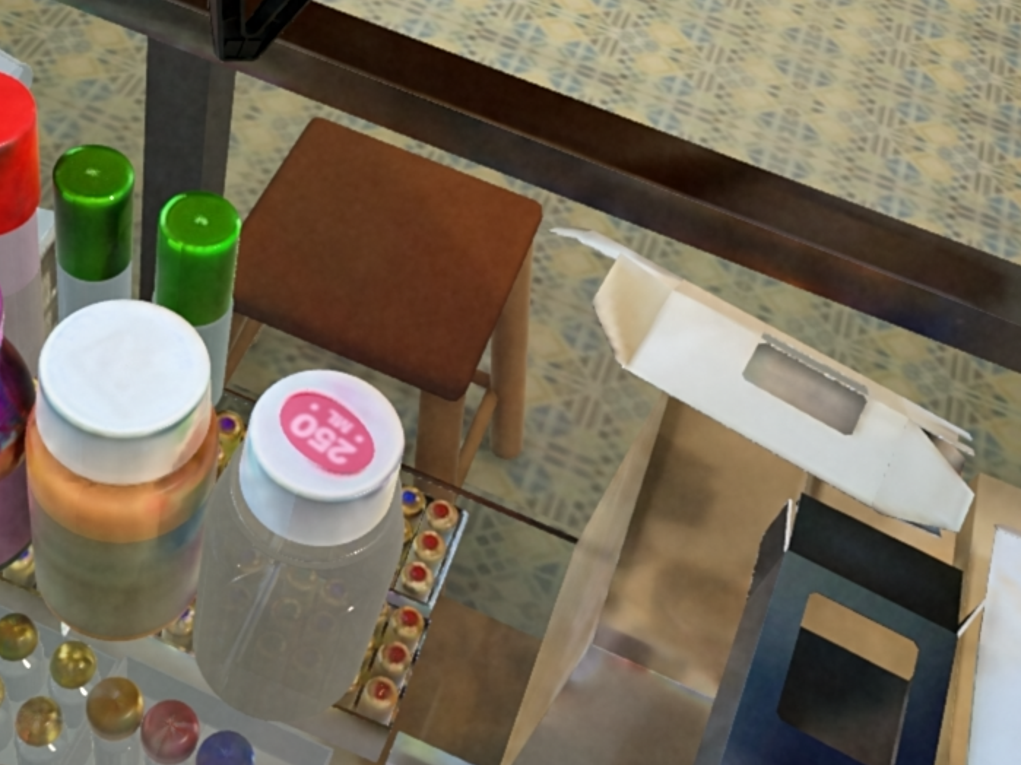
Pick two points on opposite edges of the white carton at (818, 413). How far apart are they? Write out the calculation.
Physical span ≈ 15.0 cm
Opposite edges: (599, 290), (972, 500)
Apparent span = √((972 - 599)² + (500 - 290)²) = 428 px
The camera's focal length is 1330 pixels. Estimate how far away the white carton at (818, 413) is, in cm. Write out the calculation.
Distance = focal length · physical span / apparent span = 1330 · 15.0 / 428 = 46.6 cm
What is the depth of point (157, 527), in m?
0.368
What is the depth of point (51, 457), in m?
0.361
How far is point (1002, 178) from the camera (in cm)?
209.6
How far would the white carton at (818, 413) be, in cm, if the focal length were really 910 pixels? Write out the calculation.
Distance = focal length · physical span / apparent span = 910 · 15.0 / 428 = 31.9 cm
